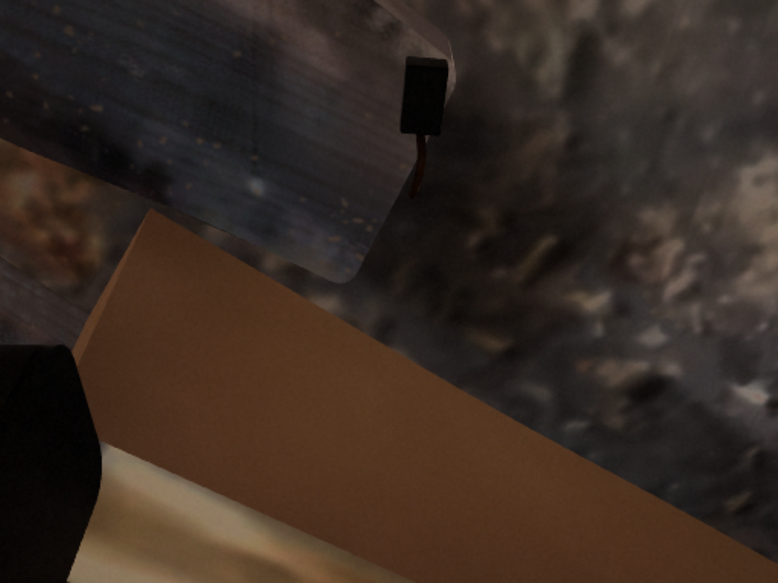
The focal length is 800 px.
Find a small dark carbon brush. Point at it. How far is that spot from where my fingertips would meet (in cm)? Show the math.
Where the fingertips would meet: at (457, 377), depth ≈ 9.2 cm
Small dark carbon brush: at (430, 105), depth ≈ 15.4 cm
Forward = object depth − fingertip depth = 15.4 − 9.2 = 6.2 cm
Right of the fingertips ≈ 0.0 cm
Down from the fingertips ≈ -4.6 cm
Total distance = √(forward² + right² + down²) = √(6.2² + 0.0² + (-4.6)²) = 7.7 cm
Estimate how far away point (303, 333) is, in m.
0.19
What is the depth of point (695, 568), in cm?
23.1
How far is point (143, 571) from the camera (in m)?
0.15
